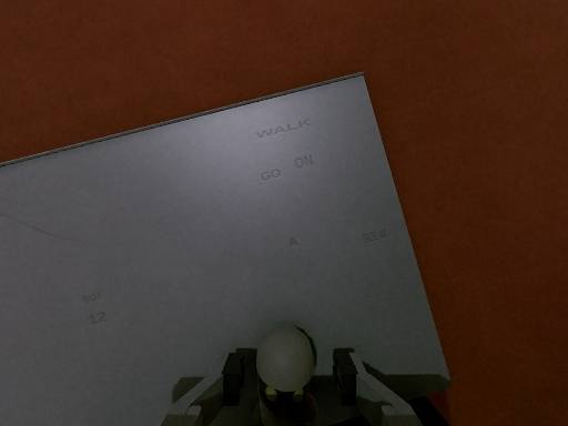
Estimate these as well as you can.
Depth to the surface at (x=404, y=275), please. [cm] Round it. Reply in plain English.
The estimated depth of the surface at (x=404, y=275) from the camera is 13 centimeters.

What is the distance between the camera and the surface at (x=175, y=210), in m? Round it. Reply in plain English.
The surface at (x=175, y=210) sits 0.13 meters from the camera.

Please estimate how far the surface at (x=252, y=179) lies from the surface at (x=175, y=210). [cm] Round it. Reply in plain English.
The direct distance between the surface at (x=252, y=179) and the surface at (x=175, y=210) works out to 6 centimeters.

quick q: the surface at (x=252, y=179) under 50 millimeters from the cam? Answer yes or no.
no

